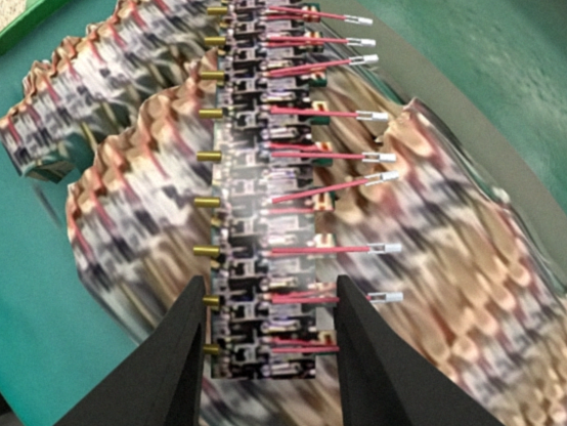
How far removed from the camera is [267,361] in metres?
0.114

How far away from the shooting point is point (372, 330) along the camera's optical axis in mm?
87

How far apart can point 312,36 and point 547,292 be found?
175 millimetres

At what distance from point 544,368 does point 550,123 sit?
0.627 feet

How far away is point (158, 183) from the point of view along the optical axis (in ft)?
0.518

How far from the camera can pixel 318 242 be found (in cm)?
12.2

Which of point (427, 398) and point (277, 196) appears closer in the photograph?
point (427, 398)

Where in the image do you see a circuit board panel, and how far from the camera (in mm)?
(268, 261), 120 mm

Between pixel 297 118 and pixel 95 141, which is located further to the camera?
pixel 95 141

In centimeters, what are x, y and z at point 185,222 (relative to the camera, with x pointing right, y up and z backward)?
(-4.1, -0.4, -15.4)

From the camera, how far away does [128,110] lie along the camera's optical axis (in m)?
0.178

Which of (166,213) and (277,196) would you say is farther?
(166,213)

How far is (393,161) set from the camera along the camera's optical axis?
12.3cm

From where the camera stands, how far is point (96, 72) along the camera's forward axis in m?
0.176

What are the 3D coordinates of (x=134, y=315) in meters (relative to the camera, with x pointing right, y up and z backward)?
(-0.066, -0.046, -0.153)

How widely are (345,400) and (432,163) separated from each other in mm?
111

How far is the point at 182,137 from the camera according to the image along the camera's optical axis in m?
0.162

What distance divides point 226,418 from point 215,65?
0.531 feet
